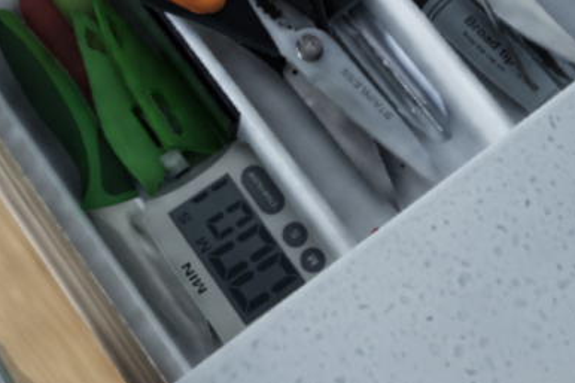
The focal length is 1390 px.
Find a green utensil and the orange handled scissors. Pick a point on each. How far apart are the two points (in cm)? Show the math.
Green utensil: at (20, 51), depth ~ 67.6 cm
Orange handled scissors: at (219, 5), depth ~ 64.8 cm
Gap across the image ~ 10.2 cm
Depth gap = 67.6 - 64.8 = 2.8 cm
Distance = sqrt(gap across the image**2 + depth gap**2) = sqrt(10.2**2 + 2.8**2) = 10.6 cm
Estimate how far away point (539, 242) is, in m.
0.507
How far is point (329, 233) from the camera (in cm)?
62.3
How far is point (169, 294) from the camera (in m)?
0.642
